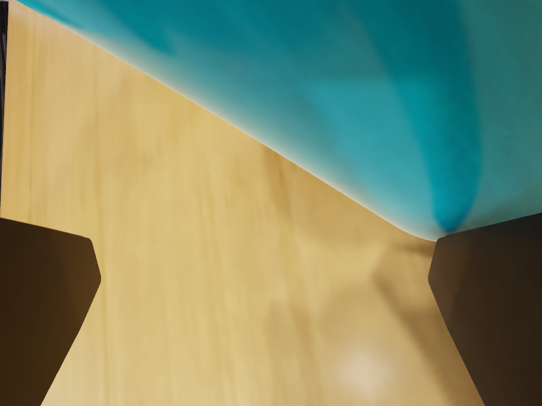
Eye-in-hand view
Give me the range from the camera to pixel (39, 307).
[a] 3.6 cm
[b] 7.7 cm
[b]
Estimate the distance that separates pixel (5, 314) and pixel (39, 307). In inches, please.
0.4 in.
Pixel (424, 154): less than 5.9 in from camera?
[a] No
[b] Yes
[b]
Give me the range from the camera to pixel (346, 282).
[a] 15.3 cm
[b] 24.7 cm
[a]
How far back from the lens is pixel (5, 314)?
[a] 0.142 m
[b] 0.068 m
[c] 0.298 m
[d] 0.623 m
[b]
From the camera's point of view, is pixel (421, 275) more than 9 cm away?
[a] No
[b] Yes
[b]
